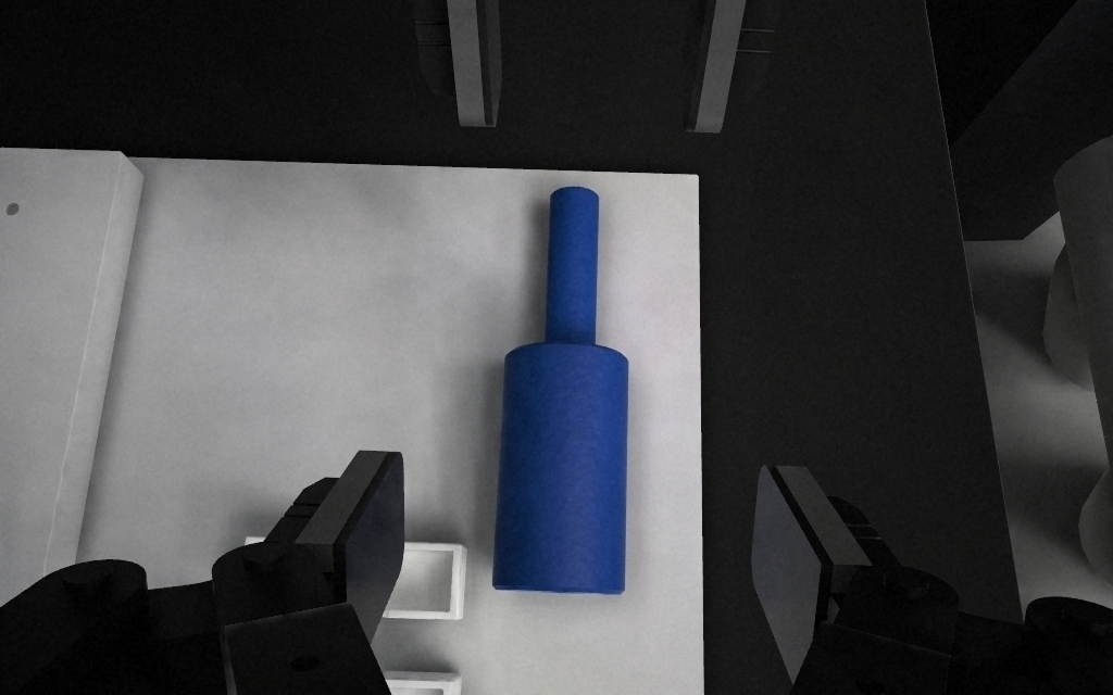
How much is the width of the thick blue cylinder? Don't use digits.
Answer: Three centimetres
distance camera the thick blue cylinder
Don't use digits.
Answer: Twenty-one centimetres
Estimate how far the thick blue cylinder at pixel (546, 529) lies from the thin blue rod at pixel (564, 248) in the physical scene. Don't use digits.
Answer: Eight centimetres
